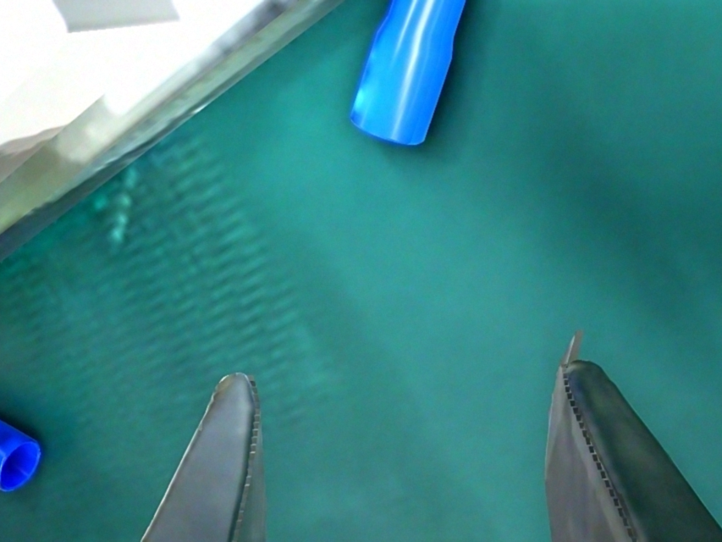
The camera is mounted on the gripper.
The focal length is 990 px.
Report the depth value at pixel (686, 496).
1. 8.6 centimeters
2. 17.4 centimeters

1.

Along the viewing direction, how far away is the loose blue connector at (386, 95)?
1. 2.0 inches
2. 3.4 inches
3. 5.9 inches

3.

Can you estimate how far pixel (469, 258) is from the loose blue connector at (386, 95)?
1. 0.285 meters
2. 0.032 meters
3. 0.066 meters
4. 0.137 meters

2.

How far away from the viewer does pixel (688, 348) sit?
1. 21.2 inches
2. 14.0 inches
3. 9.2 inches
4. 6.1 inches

4.

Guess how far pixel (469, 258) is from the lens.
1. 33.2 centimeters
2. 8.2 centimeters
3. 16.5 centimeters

3.

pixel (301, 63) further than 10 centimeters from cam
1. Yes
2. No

1.

